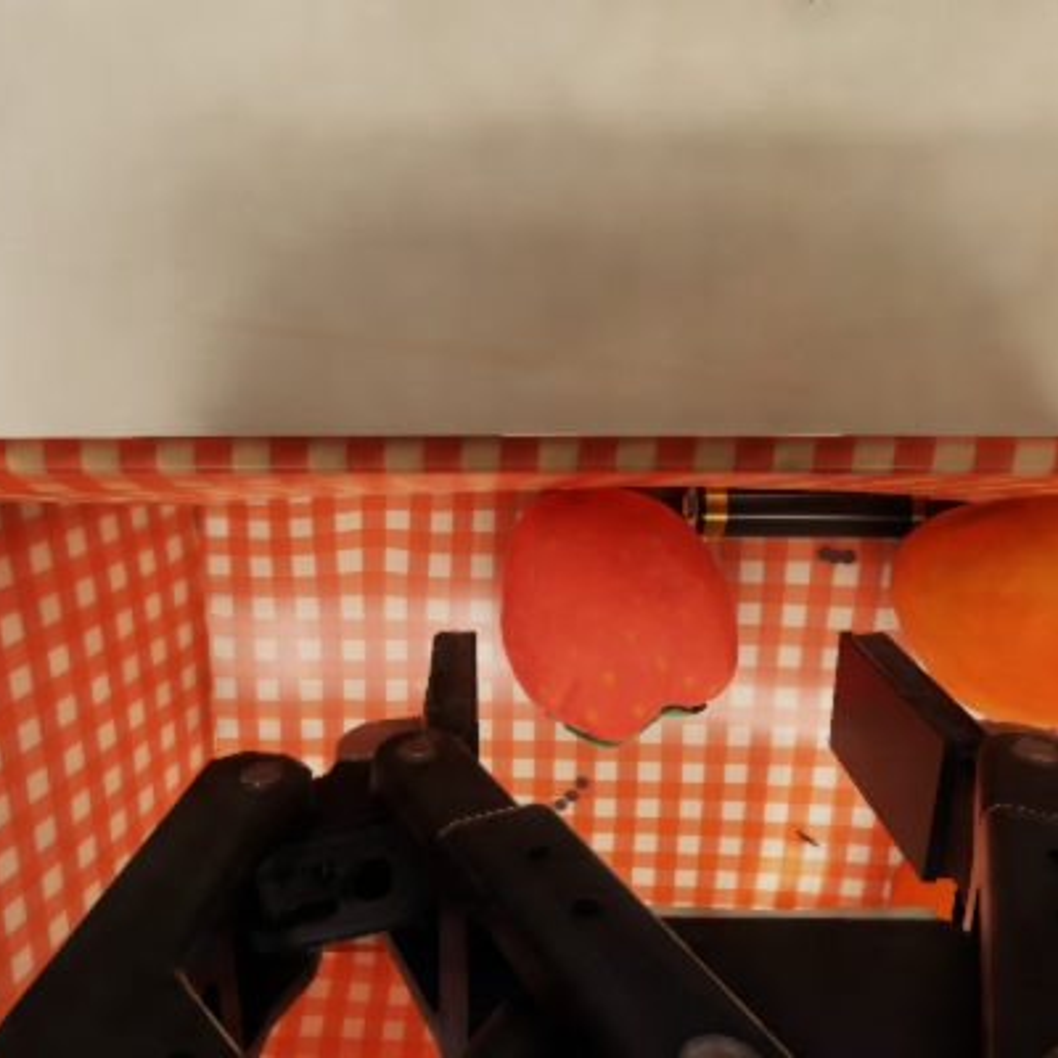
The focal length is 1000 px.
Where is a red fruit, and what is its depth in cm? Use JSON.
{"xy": [657, 633], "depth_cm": 19.2}
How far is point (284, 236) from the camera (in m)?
0.226
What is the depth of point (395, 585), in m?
0.239
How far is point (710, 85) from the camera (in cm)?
21.3
